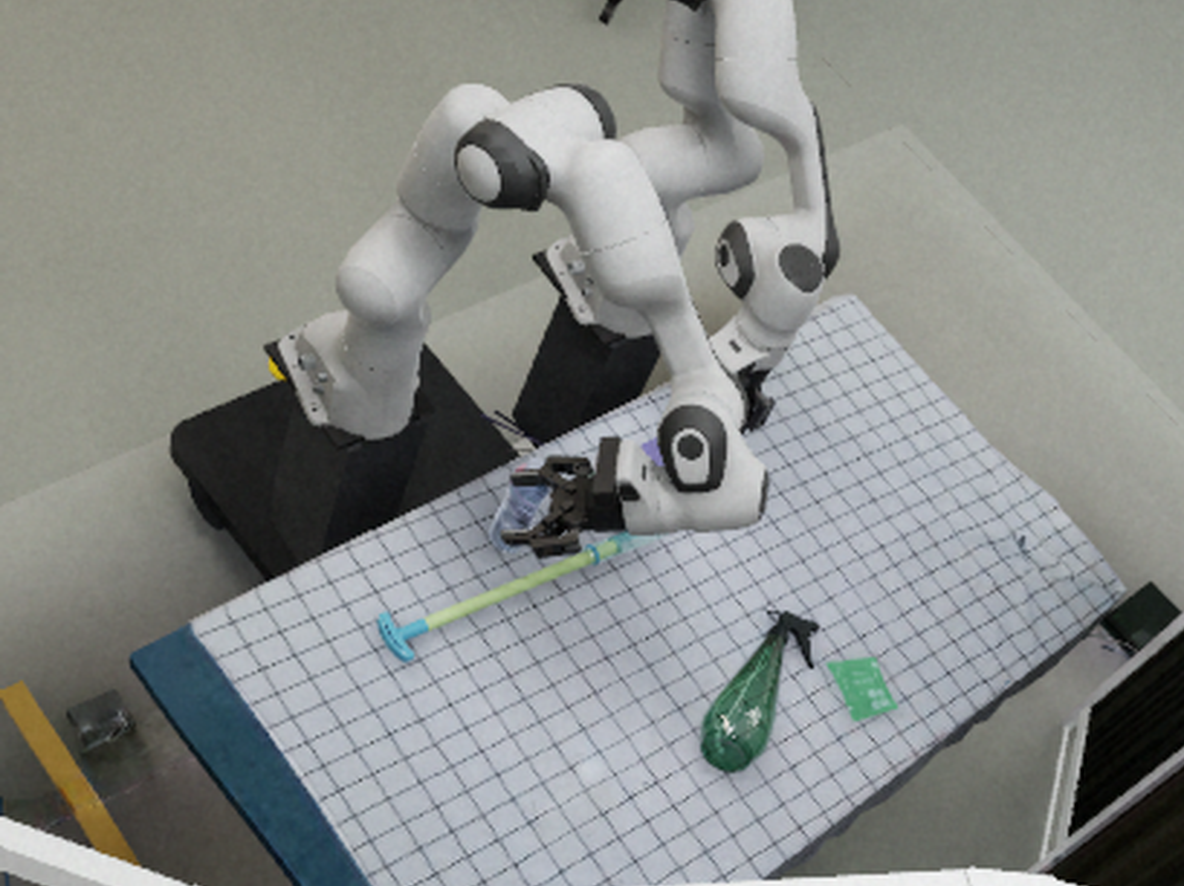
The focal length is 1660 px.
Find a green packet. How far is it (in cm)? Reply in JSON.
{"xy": [867, 678], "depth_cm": 252.0}
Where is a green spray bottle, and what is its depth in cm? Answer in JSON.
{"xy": [728, 716], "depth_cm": 229.7}
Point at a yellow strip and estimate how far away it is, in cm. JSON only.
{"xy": [36, 719], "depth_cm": 275.3}
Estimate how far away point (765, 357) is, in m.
2.318
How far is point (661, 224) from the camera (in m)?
1.942
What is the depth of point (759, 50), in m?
2.191
